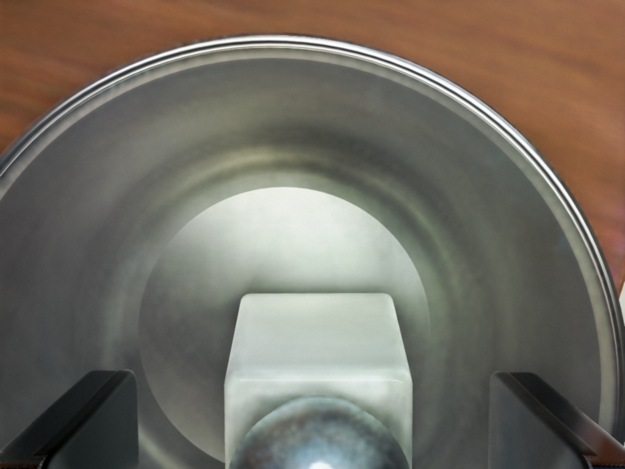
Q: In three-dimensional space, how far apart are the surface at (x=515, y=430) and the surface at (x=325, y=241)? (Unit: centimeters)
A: 7.9
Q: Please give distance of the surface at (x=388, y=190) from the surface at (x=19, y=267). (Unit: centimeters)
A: 8.1
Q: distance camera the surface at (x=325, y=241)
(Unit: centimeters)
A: 16.1
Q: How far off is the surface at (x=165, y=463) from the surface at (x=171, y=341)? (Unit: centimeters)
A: 3.0
